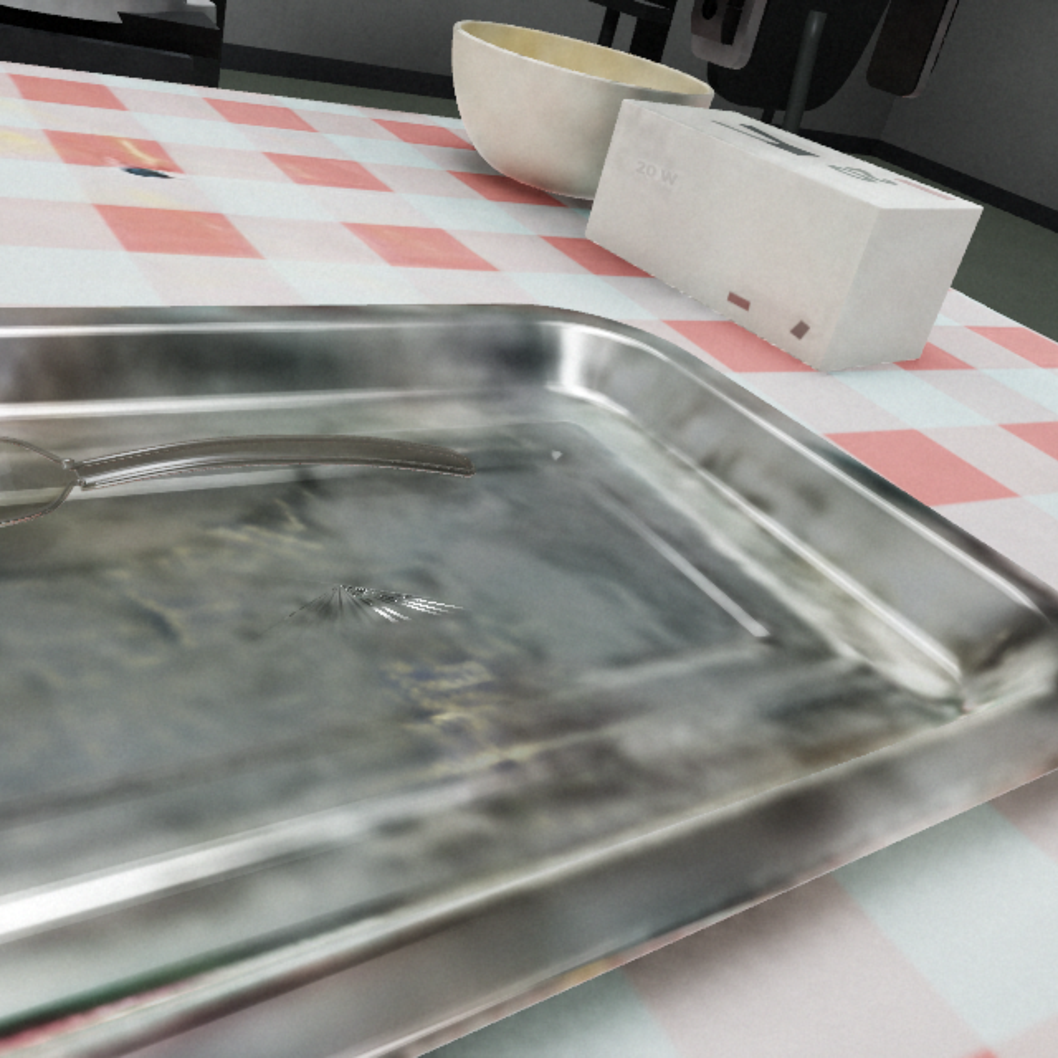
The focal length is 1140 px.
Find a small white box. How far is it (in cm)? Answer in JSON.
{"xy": [791, 228], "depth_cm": 36.6}
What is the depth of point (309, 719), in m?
0.165
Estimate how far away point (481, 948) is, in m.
0.119
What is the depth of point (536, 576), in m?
0.213
